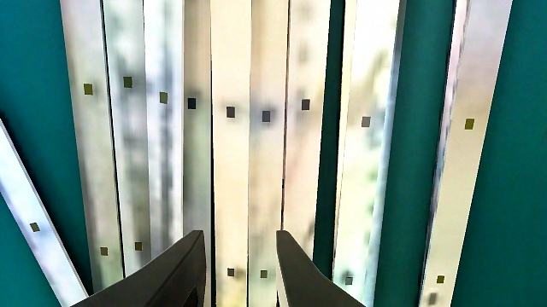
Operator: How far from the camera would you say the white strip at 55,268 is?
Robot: About 0.144 metres
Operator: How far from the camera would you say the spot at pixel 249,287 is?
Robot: About 0.146 metres
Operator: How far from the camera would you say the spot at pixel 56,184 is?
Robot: About 0.136 metres
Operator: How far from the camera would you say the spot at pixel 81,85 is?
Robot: About 0.121 metres
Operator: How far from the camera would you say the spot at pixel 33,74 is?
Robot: About 0.122 metres
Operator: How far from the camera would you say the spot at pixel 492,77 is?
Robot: About 0.117 metres
